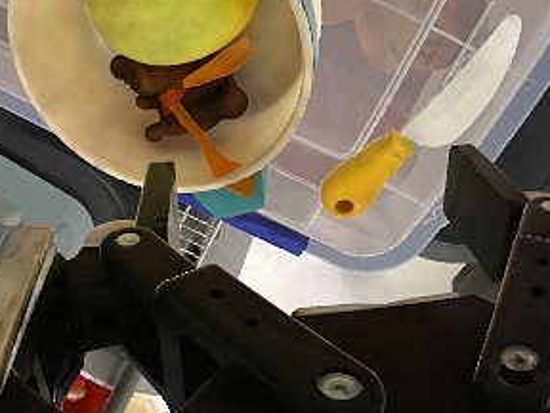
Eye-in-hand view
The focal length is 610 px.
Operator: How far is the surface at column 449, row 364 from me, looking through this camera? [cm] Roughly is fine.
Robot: Roughly 9 centimeters
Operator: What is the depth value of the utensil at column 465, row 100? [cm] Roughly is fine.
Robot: Roughly 26 centimeters
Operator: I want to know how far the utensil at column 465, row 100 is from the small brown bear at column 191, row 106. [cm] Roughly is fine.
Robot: Roughly 12 centimeters
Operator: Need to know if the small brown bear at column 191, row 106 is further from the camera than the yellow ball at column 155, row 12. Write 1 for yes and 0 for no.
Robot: 1
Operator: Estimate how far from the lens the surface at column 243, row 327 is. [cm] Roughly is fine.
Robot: Roughly 9 centimeters
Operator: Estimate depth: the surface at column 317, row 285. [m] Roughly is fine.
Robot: Roughly 1.73 meters
